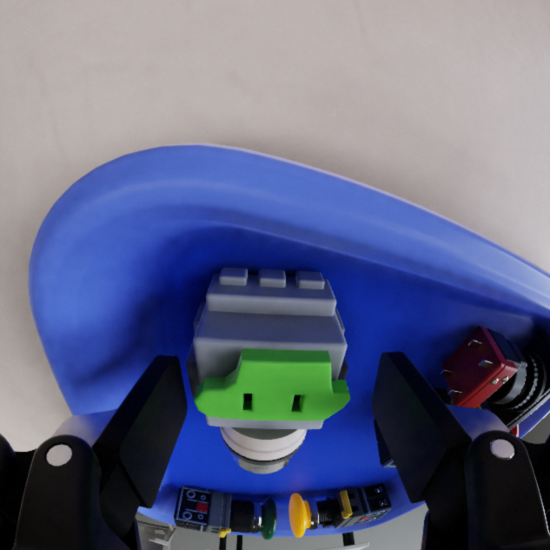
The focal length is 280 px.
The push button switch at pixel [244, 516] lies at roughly 15.4 cm from the camera.
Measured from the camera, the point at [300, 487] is 16.7 cm away.
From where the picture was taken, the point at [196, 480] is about 16.1 cm away.
